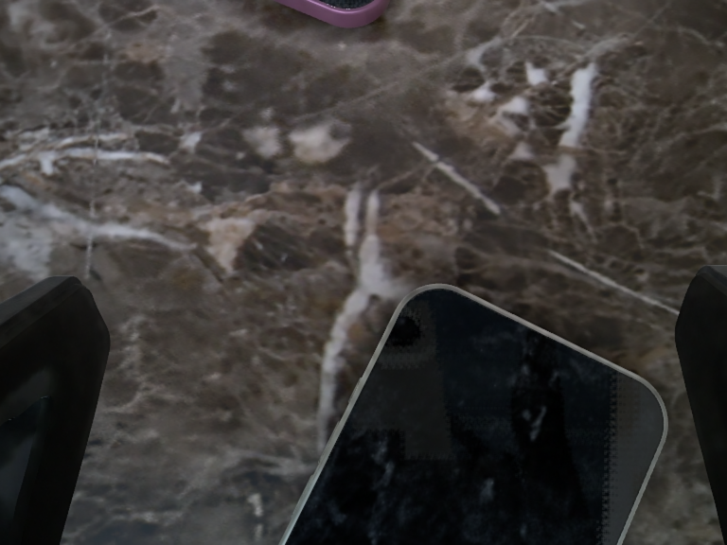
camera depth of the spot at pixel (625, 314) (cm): 15.4
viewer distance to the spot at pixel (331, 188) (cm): 16.2
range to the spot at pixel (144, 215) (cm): 16.3
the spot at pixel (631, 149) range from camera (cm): 16.1
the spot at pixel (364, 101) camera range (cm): 16.6
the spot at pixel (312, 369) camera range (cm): 15.5
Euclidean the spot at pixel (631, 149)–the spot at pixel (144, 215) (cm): 13.5
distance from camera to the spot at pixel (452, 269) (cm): 15.8
